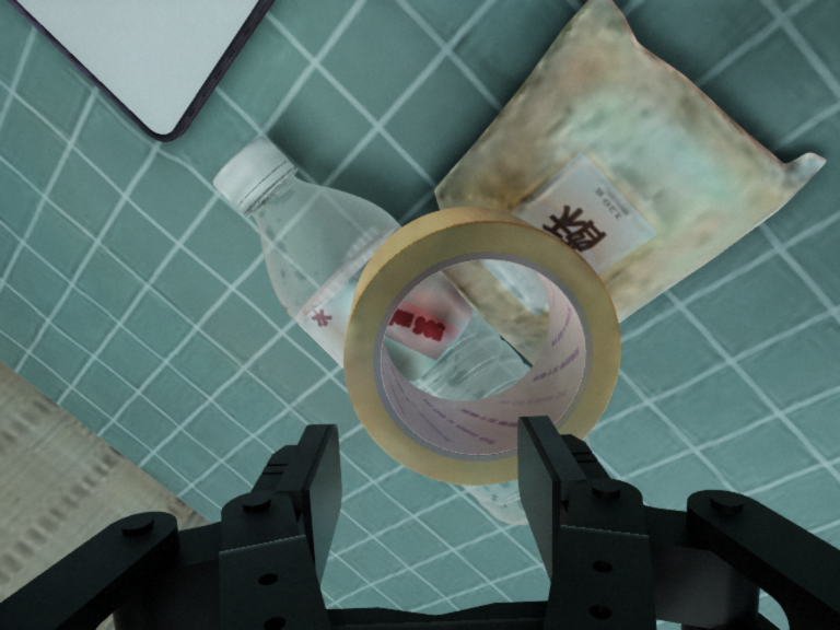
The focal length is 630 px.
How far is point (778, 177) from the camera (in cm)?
23.3
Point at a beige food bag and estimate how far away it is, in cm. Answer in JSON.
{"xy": [639, 197], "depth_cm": 23.8}
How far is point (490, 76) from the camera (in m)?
0.26
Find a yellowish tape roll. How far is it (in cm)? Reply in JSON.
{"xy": [464, 457], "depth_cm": 22.8}
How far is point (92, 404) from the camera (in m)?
0.47
